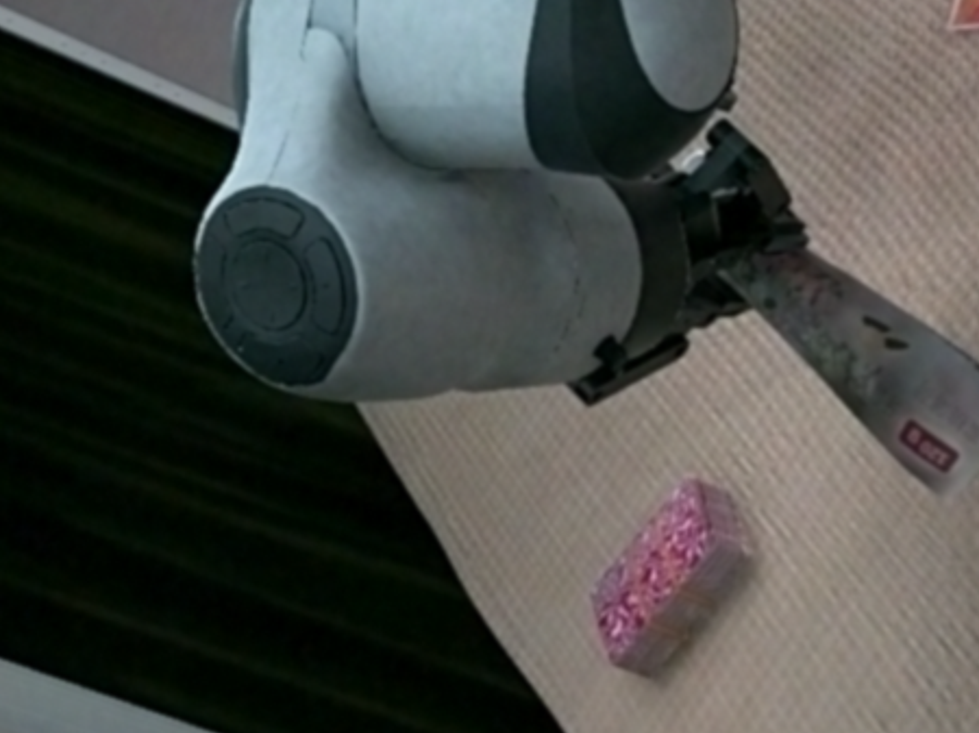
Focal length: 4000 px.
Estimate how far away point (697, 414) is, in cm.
202.9
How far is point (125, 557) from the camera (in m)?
2.399
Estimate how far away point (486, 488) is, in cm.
219.8
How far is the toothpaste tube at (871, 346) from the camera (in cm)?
165.1
